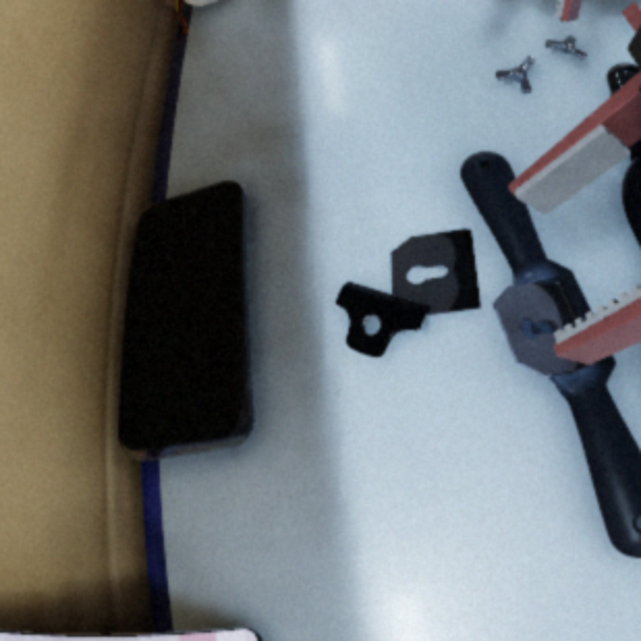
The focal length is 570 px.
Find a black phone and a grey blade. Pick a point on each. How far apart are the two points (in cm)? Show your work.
Black phone: pixel (185, 289), depth: about 28.3 cm
Grey blade: pixel (447, 289), depth: about 26.3 cm
Difference in the image plane: about 13.5 cm
Depth difference = 28.3 - 26.3 = 2.0 cm
Distance = sqrt(difference in the image plane^2 + depth difference^2) = sqrt(13.5^2 + 2.0^2) = 13.6 cm
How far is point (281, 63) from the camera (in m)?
0.39
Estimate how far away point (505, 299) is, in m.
0.23
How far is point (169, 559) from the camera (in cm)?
21.9
